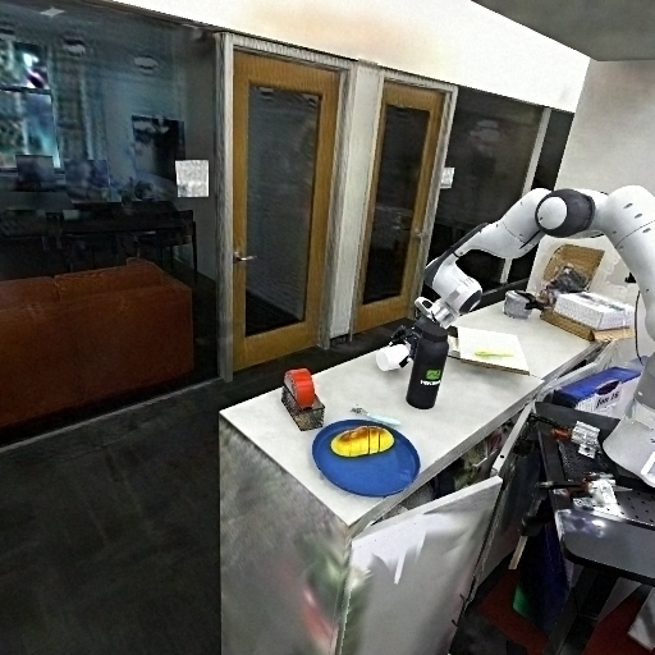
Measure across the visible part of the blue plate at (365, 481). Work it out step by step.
True span ≈ 24.4 cm
Edges: (313, 443), (418, 473)
Span in the image = √((418 - 313)² + (473 - 443)²) = 109 px
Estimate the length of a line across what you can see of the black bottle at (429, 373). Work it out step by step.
True span ≈ 8.2 cm
Edges: (412, 369), (442, 377)
Span in the image = √((442 - 412)² + (377 - 369)²) = 31 px
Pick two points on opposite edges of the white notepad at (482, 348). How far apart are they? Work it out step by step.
True span ≈ 21.9 cm
Edges: (459, 345), (524, 355)
Span in the image = √((524 - 459)² + (355 - 345)²) = 66 px
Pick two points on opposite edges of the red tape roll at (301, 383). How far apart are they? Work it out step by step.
True span ≈ 9.5 cm
Edges: (295, 369), (305, 406)
Span in the image = √((305 - 295)² + (406 - 369)²) = 38 px
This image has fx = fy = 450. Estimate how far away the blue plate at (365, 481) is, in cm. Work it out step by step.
Depth = focal length · true span / span in the image = 450 · 24.4 / 109 = 100.7 cm
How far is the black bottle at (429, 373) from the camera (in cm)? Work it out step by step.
Depth = focal length · true span / span in the image = 450 · 8.2 / 31 = 119.0 cm
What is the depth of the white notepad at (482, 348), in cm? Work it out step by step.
Depth = focal length · true span / span in the image = 450 · 21.9 / 66 = 149.3 cm
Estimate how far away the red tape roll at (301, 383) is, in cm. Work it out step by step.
Depth = focal length · true span / span in the image = 450 · 9.5 / 38 = 112.5 cm
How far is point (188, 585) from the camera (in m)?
1.831
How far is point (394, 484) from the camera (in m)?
0.967
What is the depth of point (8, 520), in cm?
203.8
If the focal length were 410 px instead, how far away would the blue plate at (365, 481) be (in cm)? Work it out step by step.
Depth = focal length · true span / span in the image = 410 · 24.4 / 109 = 91.8 cm
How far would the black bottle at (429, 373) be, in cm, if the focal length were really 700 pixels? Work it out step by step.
Depth = focal length · true span / span in the image = 700 · 8.2 / 31 = 185.2 cm
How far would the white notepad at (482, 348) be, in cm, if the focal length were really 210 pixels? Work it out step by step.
Depth = focal length · true span / span in the image = 210 · 21.9 / 66 = 69.7 cm
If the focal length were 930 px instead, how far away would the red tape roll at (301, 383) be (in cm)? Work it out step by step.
Depth = focal length · true span / span in the image = 930 · 9.5 / 38 = 232.5 cm
